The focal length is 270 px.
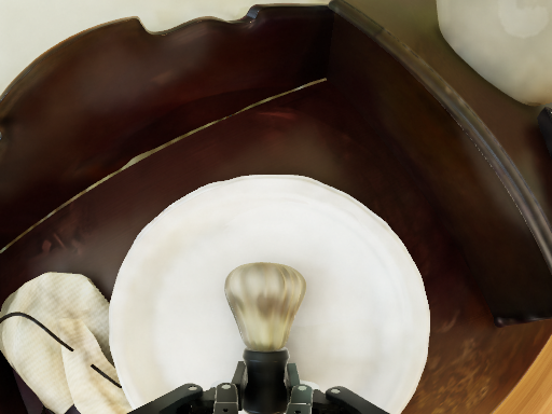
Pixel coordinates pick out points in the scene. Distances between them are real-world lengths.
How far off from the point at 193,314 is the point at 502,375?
1.085 feet

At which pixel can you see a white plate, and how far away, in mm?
(356, 289), 203 mm

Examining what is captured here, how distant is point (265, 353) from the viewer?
0.504 feet

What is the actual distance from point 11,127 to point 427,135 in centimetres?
37.6

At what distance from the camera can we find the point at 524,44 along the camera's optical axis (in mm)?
103

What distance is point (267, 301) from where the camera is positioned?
16.4 cm

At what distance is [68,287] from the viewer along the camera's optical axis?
19.4cm

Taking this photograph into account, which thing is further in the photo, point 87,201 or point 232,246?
point 87,201

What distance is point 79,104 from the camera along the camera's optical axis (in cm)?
18.0

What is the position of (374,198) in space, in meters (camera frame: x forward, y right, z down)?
(0.254, 0.098, -0.008)

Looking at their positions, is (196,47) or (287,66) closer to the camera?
(196,47)

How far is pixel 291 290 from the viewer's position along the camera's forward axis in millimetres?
166

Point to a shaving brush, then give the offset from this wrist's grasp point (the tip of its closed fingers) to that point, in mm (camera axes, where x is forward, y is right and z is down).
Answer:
(281, 291), offset (-8, 10, -69)

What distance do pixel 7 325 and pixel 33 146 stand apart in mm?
197

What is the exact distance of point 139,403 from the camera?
150 mm

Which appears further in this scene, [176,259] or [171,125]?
[171,125]

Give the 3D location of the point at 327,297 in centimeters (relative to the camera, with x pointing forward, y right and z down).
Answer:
(20.2, 4.1, 7.1)

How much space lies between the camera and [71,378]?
15.1 centimetres

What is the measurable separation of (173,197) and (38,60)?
184 mm
